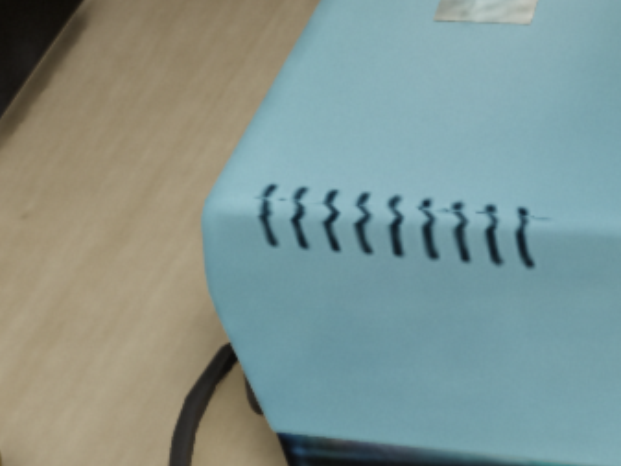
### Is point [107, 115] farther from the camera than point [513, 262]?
Yes

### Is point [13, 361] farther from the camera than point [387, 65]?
Yes

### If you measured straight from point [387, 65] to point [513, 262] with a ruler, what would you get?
Estimated: 54 mm.

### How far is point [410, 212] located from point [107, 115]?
About 195 mm.

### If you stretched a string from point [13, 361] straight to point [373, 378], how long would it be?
About 116 mm apart.

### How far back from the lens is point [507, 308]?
Looks like 510 mm.

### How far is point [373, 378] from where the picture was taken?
536 mm or so.

